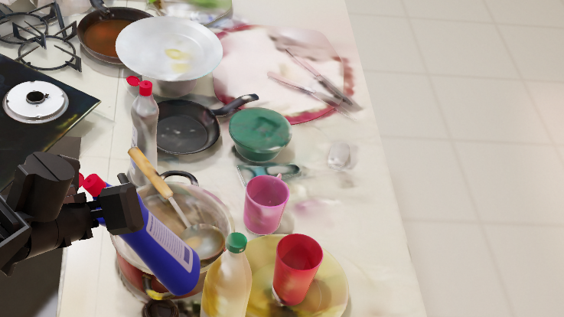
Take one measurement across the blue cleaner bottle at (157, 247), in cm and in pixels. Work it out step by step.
Actual span: about 6.4 cm
Edges: (143, 262), (173, 232)
Span in the image = sqrt((173 - 143)^2 + (262 - 232)^2) = 42 px
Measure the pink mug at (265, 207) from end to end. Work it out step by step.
Actual span: about 11.8 cm
Edges: (263, 234), (268, 175)
Span in the image = sqrt((268 - 263)^2 + (234 - 175)^2) = 59 px
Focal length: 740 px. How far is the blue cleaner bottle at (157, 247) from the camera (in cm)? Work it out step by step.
Distance from the camera = focal length * actual span / span in the image = 740 * 6.4 / 42 = 112.8 cm
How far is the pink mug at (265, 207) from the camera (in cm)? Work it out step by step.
Distance from the camera = focal length * actual span / span in the image = 740 * 11.8 / 59 = 148.0 cm
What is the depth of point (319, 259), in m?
1.314
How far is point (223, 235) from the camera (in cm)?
133.4
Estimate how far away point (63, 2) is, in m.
1.903
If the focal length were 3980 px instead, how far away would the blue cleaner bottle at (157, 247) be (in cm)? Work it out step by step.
Distance from the camera = focal length * actual span / span in the image = 3980 * 6.4 / 42 = 606.5 cm
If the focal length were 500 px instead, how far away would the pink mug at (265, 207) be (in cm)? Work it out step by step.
Distance from the camera = focal length * actual span / span in the image = 500 * 11.8 / 59 = 100.0 cm
